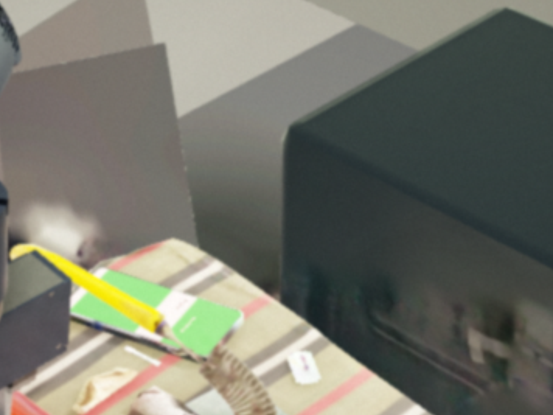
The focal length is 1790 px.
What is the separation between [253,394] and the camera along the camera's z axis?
1468mm

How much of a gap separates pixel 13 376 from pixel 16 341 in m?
0.035

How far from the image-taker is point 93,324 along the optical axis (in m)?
1.615

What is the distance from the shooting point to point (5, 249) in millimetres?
1218

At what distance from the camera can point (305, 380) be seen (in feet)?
5.120

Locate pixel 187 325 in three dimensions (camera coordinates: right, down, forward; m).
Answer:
(-0.080, 0.106, 1.609)

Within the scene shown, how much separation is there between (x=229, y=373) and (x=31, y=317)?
0.233 metres

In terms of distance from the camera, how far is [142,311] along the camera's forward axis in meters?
1.485

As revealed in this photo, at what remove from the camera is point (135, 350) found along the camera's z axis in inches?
62.67

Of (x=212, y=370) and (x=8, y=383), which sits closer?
(x=8, y=383)

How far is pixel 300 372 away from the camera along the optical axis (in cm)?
156.9

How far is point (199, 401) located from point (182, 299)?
0.137 meters

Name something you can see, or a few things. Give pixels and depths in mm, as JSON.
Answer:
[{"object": "crumpled beige scrap", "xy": [92, 386], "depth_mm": 1544}, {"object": "yellow soldering iron", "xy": [121, 302], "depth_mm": 1487}, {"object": "ribbed curved cylinder", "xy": [235, 392], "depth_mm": 1468}]

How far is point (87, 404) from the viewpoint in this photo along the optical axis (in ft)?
4.990

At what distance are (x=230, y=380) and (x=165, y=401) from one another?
7.6cm

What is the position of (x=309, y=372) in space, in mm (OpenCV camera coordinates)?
(29, 144, 1569)
